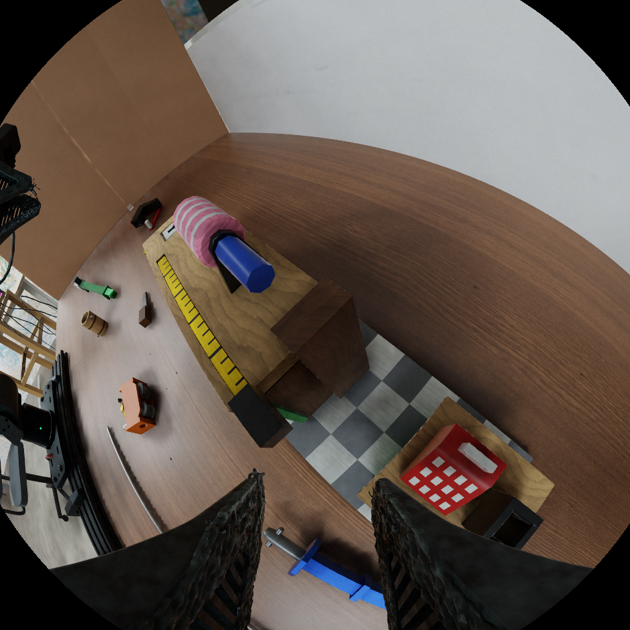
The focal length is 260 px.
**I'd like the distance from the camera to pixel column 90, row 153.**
42.4 cm.

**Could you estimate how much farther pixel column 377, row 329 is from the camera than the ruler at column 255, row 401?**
13.0 cm.

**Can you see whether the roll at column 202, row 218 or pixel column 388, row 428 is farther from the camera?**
Pixel column 388, row 428.

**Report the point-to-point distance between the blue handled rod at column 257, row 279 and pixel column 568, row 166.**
37.8 cm.

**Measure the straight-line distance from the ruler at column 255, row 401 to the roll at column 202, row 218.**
9.7 cm.

